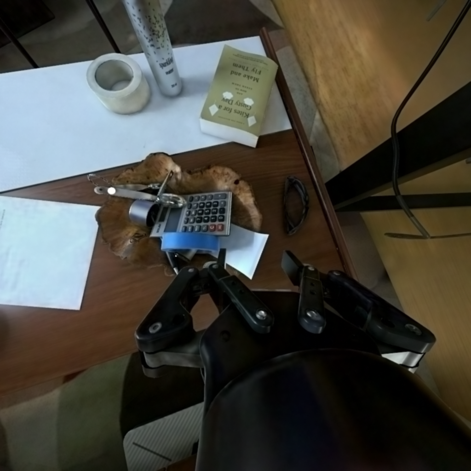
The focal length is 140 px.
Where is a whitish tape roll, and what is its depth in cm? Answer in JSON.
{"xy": [108, 64], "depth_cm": 31.4}
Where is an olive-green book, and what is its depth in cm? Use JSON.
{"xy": [246, 94], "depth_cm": 32.3}
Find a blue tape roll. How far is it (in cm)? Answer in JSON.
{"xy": [172, 244], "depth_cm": 20.5}
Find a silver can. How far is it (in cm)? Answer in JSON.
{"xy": [152, 29], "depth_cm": 24.3}
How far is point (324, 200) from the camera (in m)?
0.33
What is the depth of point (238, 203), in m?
0.29
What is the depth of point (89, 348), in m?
0.28
